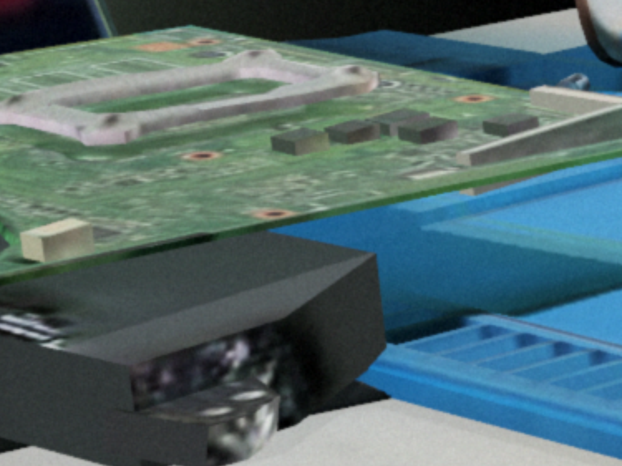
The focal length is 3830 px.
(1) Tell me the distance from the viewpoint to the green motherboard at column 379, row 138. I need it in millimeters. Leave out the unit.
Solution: 505
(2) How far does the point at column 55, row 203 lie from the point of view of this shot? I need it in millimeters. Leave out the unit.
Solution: 473
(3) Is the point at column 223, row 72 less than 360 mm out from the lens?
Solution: No.
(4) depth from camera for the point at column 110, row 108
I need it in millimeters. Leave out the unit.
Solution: 530
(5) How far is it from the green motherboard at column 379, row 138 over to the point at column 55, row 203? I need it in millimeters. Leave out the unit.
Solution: 52
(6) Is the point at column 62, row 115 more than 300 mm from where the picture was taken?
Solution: Yes.
